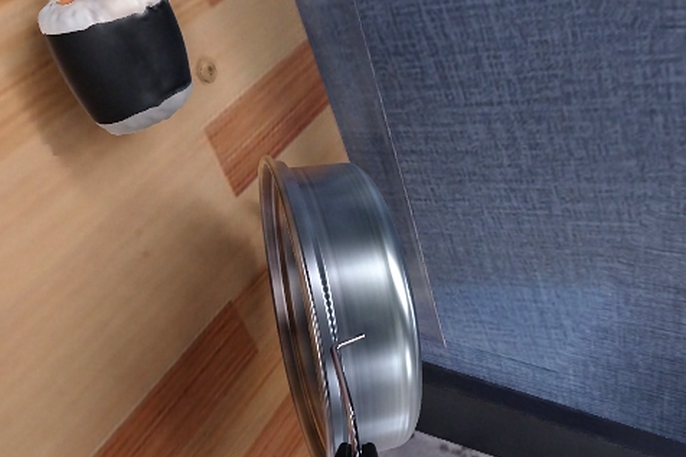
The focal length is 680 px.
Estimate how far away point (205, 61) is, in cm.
22.6
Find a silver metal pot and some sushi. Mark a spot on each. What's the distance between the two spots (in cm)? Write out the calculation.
Silver metal pot: at (363, 329), depth ≈ 16.6 cm
Sushi: at (126, 61), depth ≈ 16.6 cm
Offset in the image plane ≈ 8.8 cm
Depth offset = 16.6 - 16.6 = 0.0 cm
Total distance = √(offset in the image plane² + depth offset²) = √(8.8² + 0.0²) = 8.8 cm
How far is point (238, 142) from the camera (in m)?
0.24
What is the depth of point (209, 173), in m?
0.24
